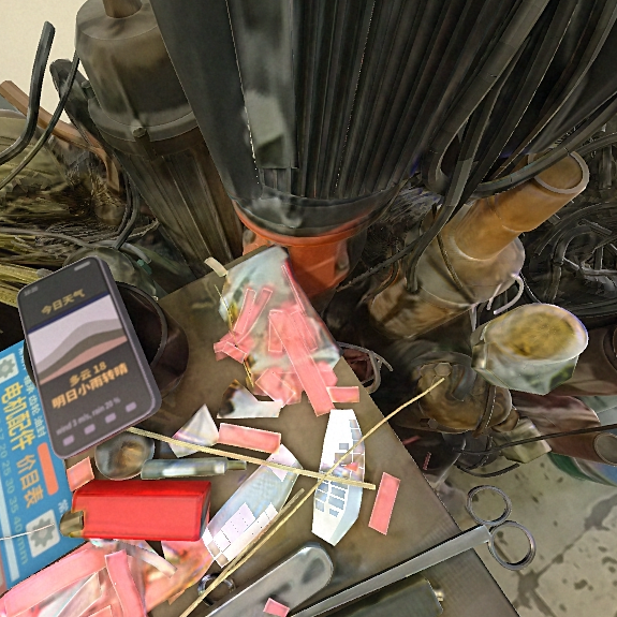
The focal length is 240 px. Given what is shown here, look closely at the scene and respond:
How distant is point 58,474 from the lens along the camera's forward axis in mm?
161

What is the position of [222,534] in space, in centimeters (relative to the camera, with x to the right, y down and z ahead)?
(-7.3, 18.6, 16.0)

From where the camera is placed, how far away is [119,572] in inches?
5.11

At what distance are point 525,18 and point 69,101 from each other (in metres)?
0.466

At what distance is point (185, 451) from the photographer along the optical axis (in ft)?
0.592

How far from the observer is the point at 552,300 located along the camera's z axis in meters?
0.629

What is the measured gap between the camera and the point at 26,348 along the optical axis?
156 mm

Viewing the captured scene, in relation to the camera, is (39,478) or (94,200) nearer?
(39,478)

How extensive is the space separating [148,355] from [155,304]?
0.059 meters

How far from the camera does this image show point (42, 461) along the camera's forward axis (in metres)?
0.163

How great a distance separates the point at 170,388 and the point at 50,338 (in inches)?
3.86

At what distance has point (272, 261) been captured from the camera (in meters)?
0.279

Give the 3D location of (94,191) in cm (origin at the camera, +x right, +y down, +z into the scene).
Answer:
(-49.0, -24.9, 50.5)

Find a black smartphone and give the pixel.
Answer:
(70,341)

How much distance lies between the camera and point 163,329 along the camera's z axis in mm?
190

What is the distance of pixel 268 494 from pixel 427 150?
29.1 cm

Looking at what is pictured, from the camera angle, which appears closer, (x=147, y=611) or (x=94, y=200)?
(x=147, y=611)

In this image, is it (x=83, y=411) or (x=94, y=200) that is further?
(x=94, y=200)
